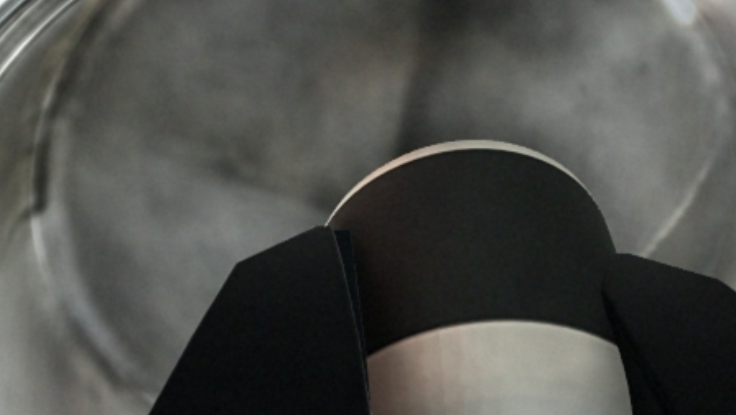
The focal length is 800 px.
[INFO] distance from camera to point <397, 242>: 7 cm
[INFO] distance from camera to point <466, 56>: 9 cm
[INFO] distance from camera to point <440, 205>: 7 cm
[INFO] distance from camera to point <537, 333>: 6 cm
